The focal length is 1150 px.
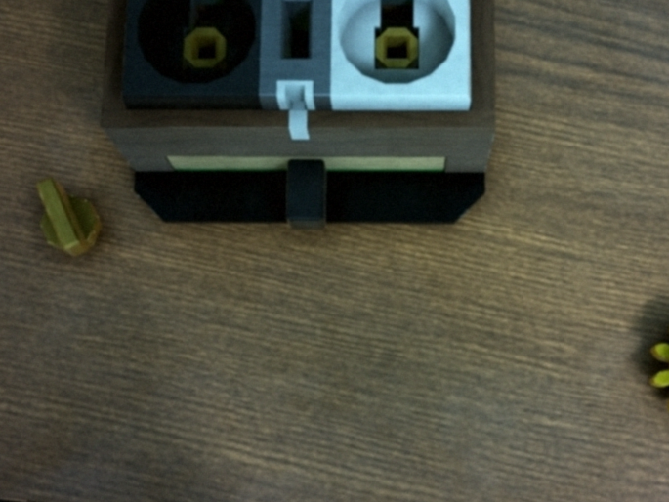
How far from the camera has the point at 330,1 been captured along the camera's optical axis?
393mm

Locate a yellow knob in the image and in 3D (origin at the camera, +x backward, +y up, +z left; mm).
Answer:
(71, 215), at (-432, 13, 97)

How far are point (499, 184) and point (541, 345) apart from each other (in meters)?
0.065

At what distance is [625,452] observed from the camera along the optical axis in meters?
0.420

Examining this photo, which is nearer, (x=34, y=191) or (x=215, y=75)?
(x=215, y=75)

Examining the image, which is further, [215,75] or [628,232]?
[628,232]

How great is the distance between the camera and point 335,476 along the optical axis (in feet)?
1.394

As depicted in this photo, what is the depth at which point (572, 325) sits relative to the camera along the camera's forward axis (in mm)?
432

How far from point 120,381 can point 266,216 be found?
0.273 feet

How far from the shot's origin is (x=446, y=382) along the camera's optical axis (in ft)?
1.411

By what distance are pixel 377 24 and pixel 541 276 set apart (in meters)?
0.114

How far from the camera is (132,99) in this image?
0.392m

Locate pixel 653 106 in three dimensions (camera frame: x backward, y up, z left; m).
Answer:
(-0.449, 0.057, -0.126)

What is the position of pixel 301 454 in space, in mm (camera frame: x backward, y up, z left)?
(-427, -76, 12)

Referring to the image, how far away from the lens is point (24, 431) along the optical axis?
435mm

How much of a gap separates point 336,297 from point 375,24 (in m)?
0.104

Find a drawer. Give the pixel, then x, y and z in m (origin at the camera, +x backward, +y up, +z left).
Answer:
(301,212), at (-0.425, 0.014, 0.012)

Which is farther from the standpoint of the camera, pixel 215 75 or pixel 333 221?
pixel 333 221

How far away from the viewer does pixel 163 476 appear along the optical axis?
1.406 feet
